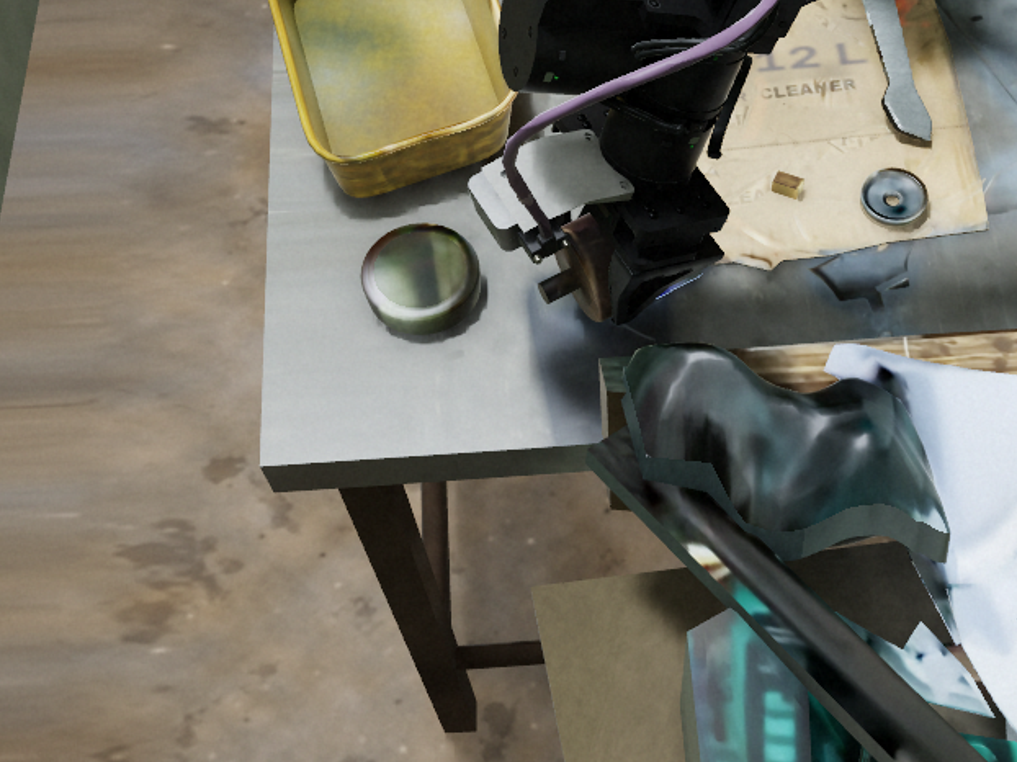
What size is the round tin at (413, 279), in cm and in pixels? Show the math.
Physical size: about 7.7 cm
Edge pixels: (363, 288), (480, 269)
Size in the image = sqrt((480 - 363)^2 + (288 - 269)^2) = 119 px
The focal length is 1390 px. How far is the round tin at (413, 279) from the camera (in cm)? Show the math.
Distance from the camera = focal length * physical size / size in the image = 1390 * 7.7 / 119 = 89.9 cm
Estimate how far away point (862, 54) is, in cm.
101.5
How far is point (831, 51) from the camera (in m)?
1.016
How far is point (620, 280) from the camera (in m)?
0.802
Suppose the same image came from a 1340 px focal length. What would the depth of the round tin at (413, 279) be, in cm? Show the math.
Distance from the camera = focal length * physical size / size in the image = 1340 * 7.7 / 119 = 86.7 cm
